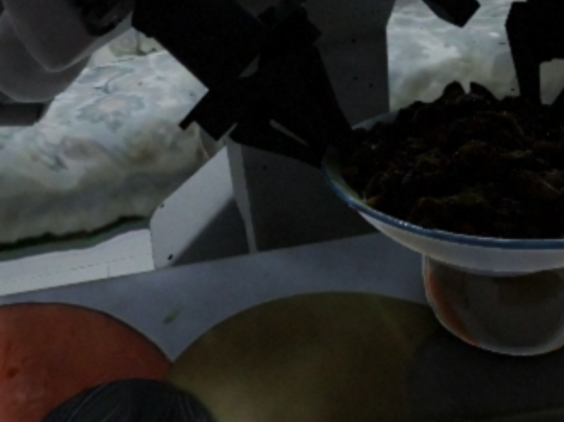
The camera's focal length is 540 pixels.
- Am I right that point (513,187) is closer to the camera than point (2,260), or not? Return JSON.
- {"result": true}
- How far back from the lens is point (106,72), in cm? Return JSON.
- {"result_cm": 184.9}
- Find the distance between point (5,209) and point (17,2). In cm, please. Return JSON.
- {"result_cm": 129.1}
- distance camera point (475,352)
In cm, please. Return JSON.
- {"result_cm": 49.1}
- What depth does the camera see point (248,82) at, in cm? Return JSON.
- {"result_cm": 33.6}
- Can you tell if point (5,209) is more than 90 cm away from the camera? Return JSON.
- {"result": true}
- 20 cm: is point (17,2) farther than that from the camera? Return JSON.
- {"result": true}
